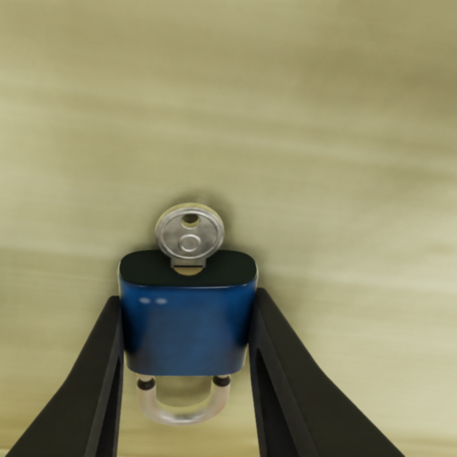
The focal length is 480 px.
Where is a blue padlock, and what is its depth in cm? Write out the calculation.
Position in the image: (183, 331)
Edges: (123, 337), (248, 337)
Size in pixels = 248 − 123 = 125 px
Actual size ≈ 3.3 cm
Distance = focal length × actual size ÷ size in pixels = 480 × 3.3 ÷ 125 = 12.7 cm
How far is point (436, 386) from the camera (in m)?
0.166
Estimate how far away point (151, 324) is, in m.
0.122
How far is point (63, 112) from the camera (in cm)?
10.2
